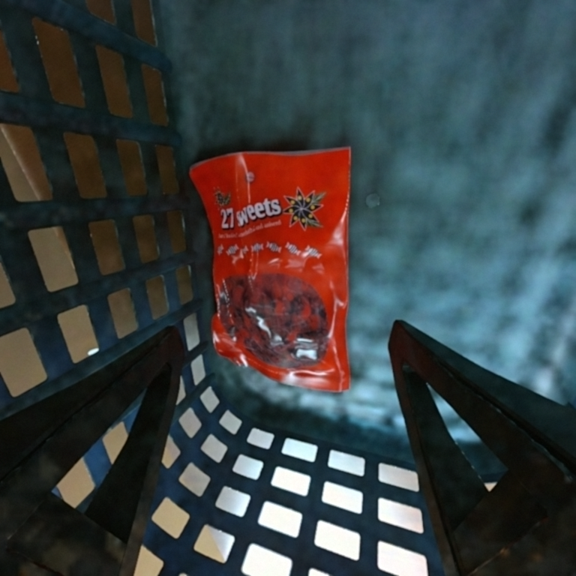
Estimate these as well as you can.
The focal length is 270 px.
what's the real distance the spot at column 520, row 373 to the red snack bag at column 289, row 300

146 mm

what's the real distance the spot at column 36, row 271 to the spot at column 31, row 331

24 mm

what's the real distance the spot at column 48, row 9 to the spot at column 4, row 172

62 mm

what's the real distance the spot at column 34, row 241 to the spot at column 447, row 121

351 mm

How far away does the red snack bag at column 289, row 300 sit from the point where this was shot?

174 mm

Does the spot at column 36, row 271 lie beyond 70 mm of the camera?

yes

